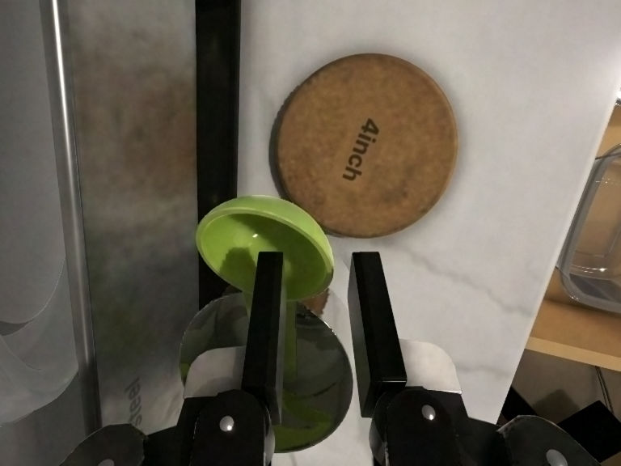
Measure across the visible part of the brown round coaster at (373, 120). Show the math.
Real span: about 9.8 cm
Edge pixels: (300, 85), (435, 204)
Span in the image = sqrt((435 - 300)^2 + (204 - 85)^2) = 180 px
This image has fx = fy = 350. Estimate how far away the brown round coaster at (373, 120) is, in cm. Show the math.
Depth = focal length * real span / span in the image = 350 * 9.8 / 180 = 19.1 cm
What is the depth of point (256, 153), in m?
0.215
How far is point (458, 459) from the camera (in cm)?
5.8
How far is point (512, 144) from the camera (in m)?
0.189
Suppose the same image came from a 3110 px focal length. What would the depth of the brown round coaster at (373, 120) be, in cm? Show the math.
Depth = focal length * real span / span in the image = 3110 * 9.8 / 180 = 169.3 cm
